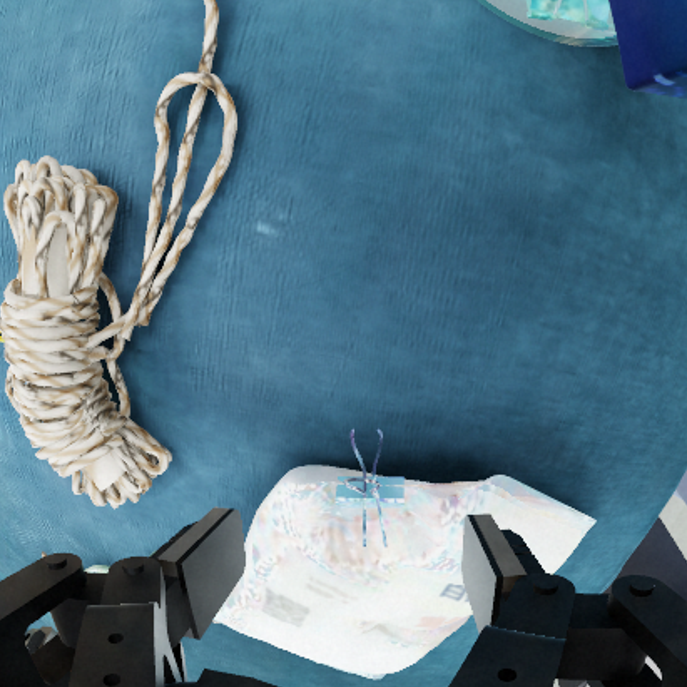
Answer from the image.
Determine the left-right offset of pixel [391, 495] from the fingertips. (in inches) Just the number. Count left as positive. -> -0.5
Which way and how far, horizontally and vertically, to line the fingers up with the beige rope at [181, 174]? (in inches) Just the number. Positive means left and down. -> 2.5, -4.7
How far ahead of the fingertips is pixel [391, 495], measured along the gripper's pointing direction? (in inches) Just the number. -> 1.8
